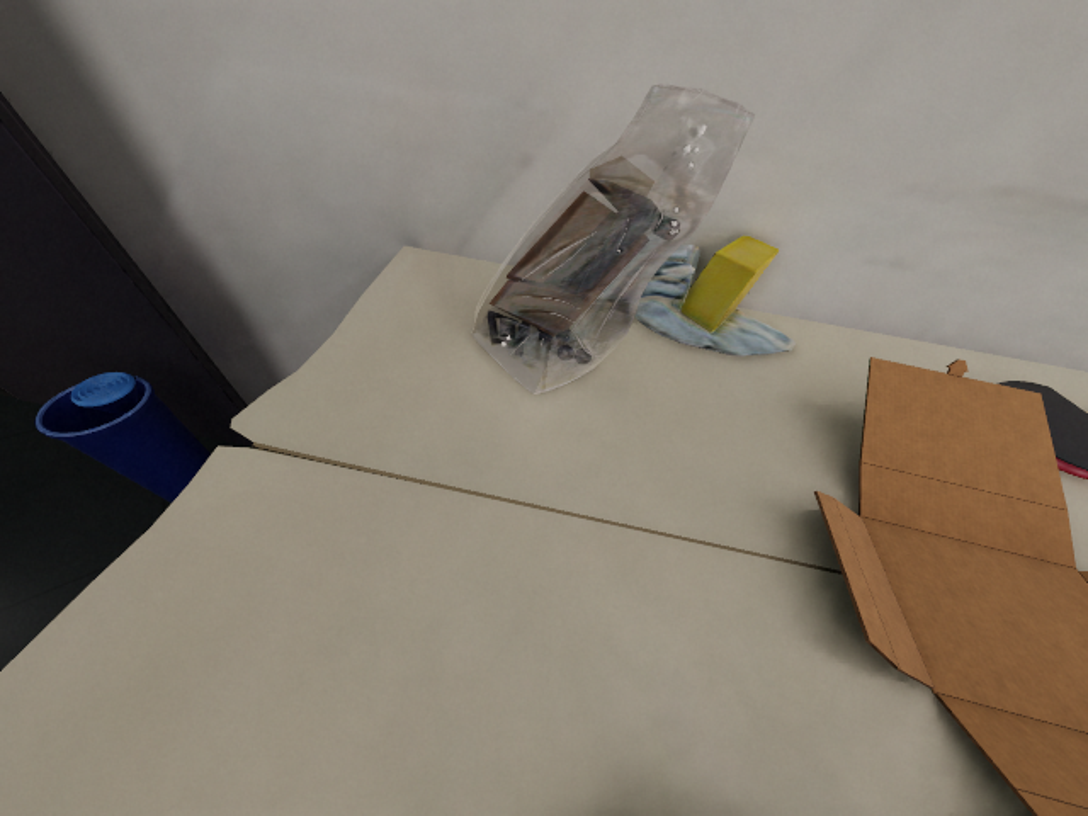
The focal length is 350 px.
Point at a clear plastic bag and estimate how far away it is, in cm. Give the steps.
Position in the image: (577, 279)
Opposite edges: (559, 192), (660, 266)
Apparent span = sqrt((660 - 559)^2 + (266 - 192)^2) = 125 px
Real span: about 11.1 cm
Depth = focal length * real span / apparent span = 350 * 11.1 / 125 = 31.1 cm
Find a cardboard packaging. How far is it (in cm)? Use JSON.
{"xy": [1000, 604], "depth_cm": 28.3}
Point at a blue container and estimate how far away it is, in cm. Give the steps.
Position in the image: (104, 407)
Opposite edges: (107, 465), (150, 384)
Apparent span = sqrt((150 - 107)^2 + (465 - 384)^2) = 92 px
Real span: about 20.7 cm
Depth = focal length * real span / apparent span = 350 * 20.7 / 92 = 78.8 cm
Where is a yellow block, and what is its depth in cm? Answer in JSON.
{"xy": [726, 266], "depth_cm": 43.7}
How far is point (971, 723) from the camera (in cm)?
22.2
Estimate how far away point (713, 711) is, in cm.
22.0
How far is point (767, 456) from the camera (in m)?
0.364
